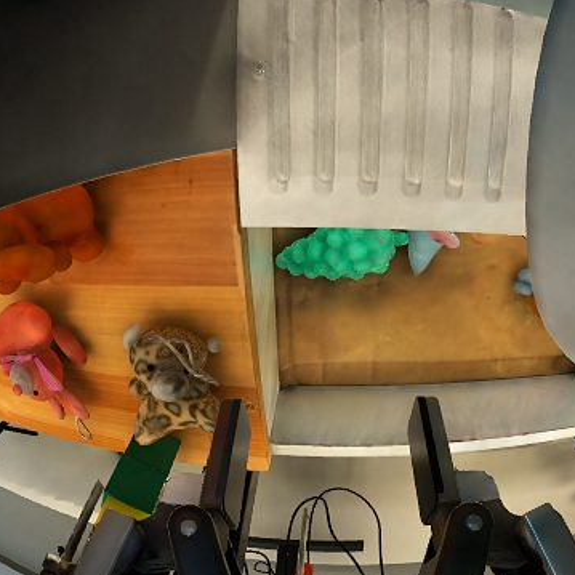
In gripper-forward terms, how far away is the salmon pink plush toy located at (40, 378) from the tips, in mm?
It's 25 mm.

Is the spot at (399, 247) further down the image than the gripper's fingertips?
No.

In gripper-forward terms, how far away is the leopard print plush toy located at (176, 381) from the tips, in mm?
It's 24 mm.

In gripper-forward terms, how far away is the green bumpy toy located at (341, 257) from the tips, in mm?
It's 121 mm.

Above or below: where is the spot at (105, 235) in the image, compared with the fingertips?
The spot at (105, 235) appears above the fingertips in the image.

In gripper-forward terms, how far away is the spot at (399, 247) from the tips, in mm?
It's 153 mm.

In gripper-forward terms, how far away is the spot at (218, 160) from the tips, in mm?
It's 71 mm.

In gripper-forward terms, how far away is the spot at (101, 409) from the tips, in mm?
It's 46 mm.

